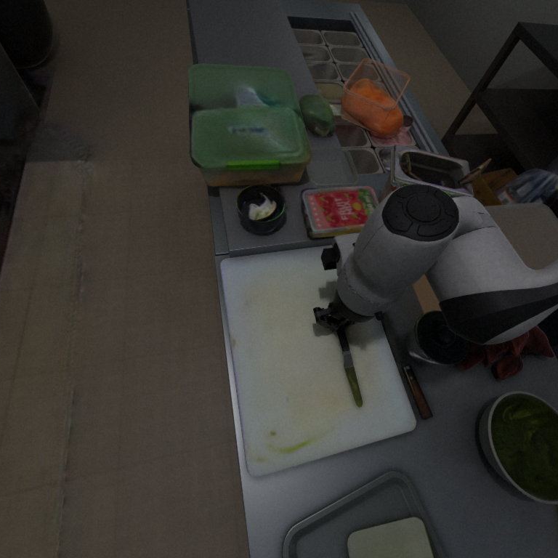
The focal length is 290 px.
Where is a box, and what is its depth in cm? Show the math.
Position in the image: (232, 144)
Opposite edges: (189, 125), (303, 122)
Span in pixels = sqrt((303 - 189)**2 + (125 - 122)**2) = 114 px
Real span ~ 25.9 cm
Distance from the camera = focal length * real span / span in pixels = 290 * 25.9 / 114 = 65.9 cm
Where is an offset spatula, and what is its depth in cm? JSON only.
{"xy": [347, 368], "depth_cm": 55.2}
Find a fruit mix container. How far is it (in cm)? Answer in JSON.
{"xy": [341, 213], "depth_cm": 63.3}
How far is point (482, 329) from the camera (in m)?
0.299
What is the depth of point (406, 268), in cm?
29.7
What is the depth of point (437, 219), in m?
0.274
